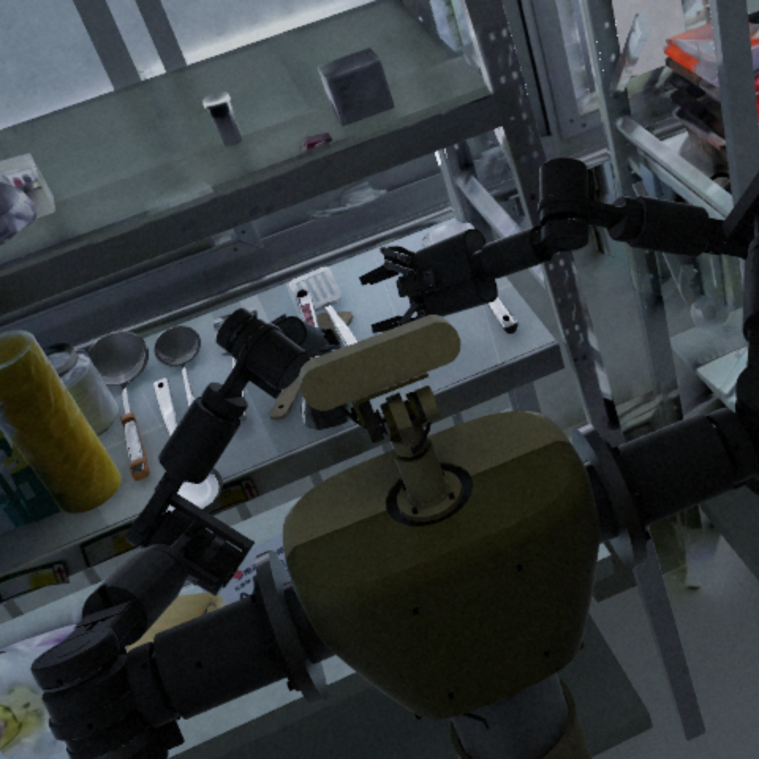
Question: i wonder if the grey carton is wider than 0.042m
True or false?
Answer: true

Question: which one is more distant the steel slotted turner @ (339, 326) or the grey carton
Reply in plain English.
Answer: Of the pair the steel slotted turner @ (339, 326) and the grey carton, the one farther out is the steel slotted turner.

